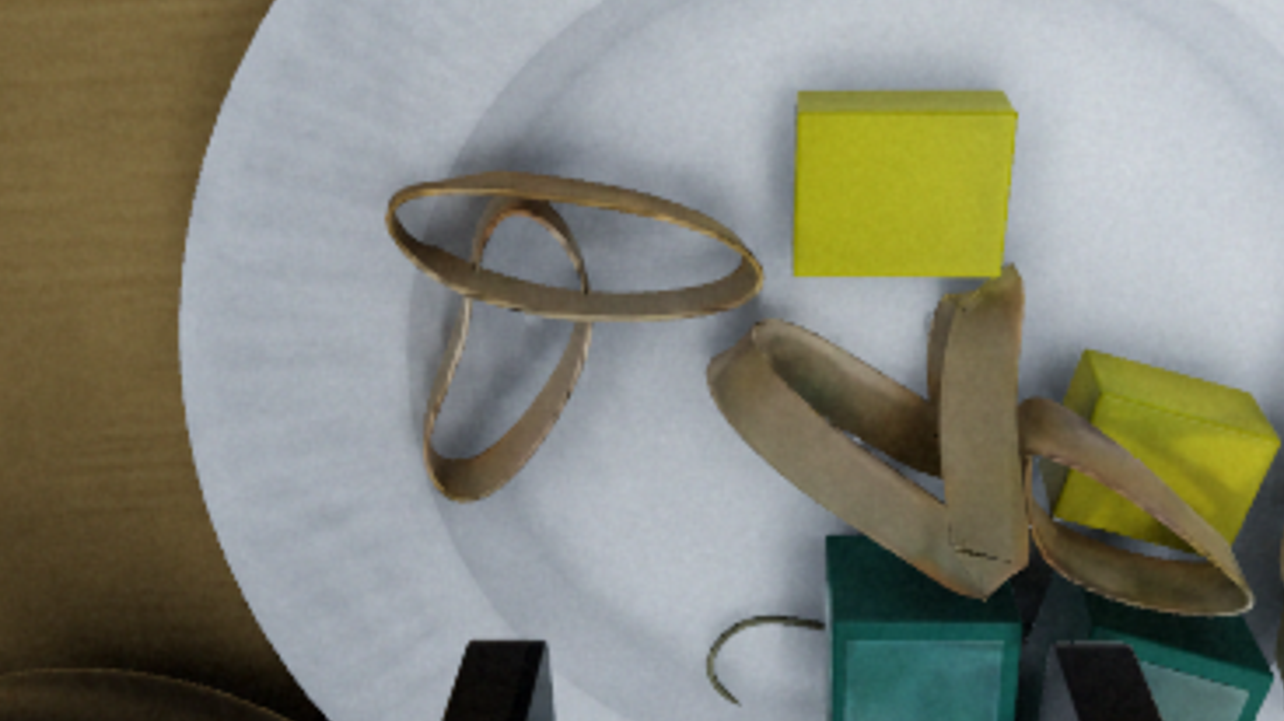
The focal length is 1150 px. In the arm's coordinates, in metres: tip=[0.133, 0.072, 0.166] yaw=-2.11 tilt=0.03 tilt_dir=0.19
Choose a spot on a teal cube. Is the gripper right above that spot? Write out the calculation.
Teal cube: pixel (935, 649)
Spot straight below the gripper: (793, 274)
Gap right in the picture ≈ 0.024 m
Gap up in the picture ≈ -0.056 m
Picture right, in the arm's axes = (cos(yaw), sin(yaw)) = (cos(-2.11), sin(-2.11)) = (-0.513, -0.858)
Picture up, in the arm's axes = (-sin(yaw), cos(yaw)) = (0.858, -0.513)
Move = gap right · picture right + gap up · picture up = 0.024 · (-0.513, -0.858) + (-0.056) · (0.858, -0.513) = (-0.060, 0.008) m
New position = tip + move = (0.133, 0.072) + (-0.060, 0.008) = (0.073, 0.080) m
Length of the move = √((-0.060)² + 0.008²) = 0.061 m
Lined up (within 0.02 m)? 0.061 ≥ 0.02, so no
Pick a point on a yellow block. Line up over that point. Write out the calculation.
Yellow block: pixel (886, 208)
Spot straight below the gripper: (793, 274)
Gap right in the picture ≈ 0.014 m
Gap up in the picture ≈ 0.018 m
Picture right, in the arm's axes = (cos(yaw), sin(yaw)) = (cos(-2.11), sin(-2.11)) = (-0.513, -0.858)
Picture up, in the arm's axes = (-sin(yaw), cos(yaw)) = (0.858, -0.513)
Move = gap right · picture right + gap up · picture up = 0.014 · (-0.513, -0.858) + 0.018 · (0.858, -0.513) = (0.008, -0.021) m
New position = tip + move = (0.133, 0.072) + (0.008, -0.021) = (0.141, 0.051) m
Length of the move = √(0.008² + (-0.021)²) = 0.022 m
Lined up before the move (within 0.02 m)? 0.022 ≥ 0.02, so no
